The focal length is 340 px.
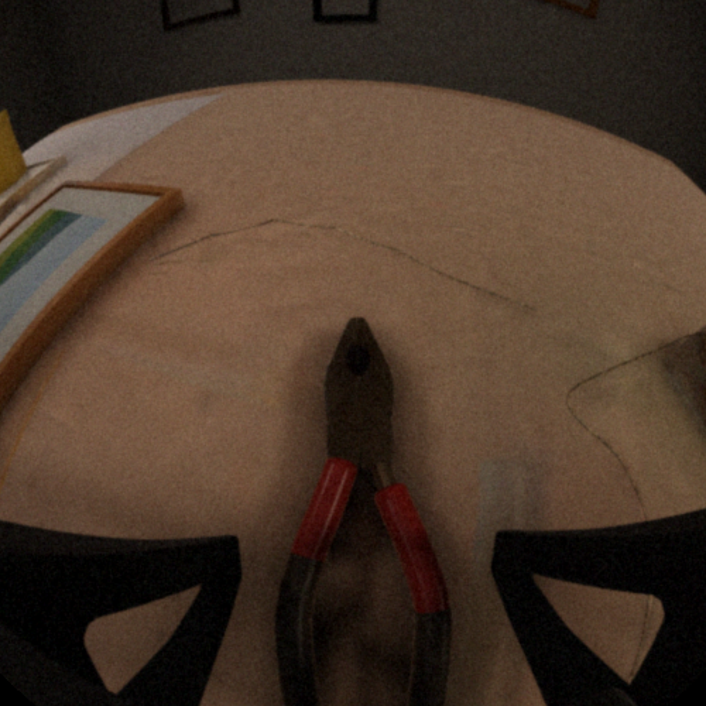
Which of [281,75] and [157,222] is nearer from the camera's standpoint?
[157,222]

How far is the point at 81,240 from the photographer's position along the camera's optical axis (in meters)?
0.167

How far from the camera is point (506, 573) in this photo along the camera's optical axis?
0.071 metres

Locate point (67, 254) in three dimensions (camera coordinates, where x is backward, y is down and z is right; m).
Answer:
(-0.159, -0.059, -0.186)

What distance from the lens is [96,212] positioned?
7.34 inches

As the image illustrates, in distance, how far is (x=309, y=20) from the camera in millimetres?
1046

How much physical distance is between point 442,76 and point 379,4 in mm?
469

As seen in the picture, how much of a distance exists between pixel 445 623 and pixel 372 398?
75mm

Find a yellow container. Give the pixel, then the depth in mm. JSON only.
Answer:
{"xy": [0, 167], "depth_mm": 239}

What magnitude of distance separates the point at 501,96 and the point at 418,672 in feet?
6.078

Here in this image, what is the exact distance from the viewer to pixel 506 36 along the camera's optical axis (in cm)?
92.8

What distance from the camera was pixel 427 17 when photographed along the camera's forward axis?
0.953 meters

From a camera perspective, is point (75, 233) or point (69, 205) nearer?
point (75, 233)

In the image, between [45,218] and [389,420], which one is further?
[45,218]

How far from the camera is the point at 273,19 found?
3.436 feet

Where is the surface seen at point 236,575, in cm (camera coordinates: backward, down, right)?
(-7.5, 6.1, -3.1)

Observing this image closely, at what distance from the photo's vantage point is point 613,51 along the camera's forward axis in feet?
2.544

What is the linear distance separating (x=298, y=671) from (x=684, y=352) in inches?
8.13
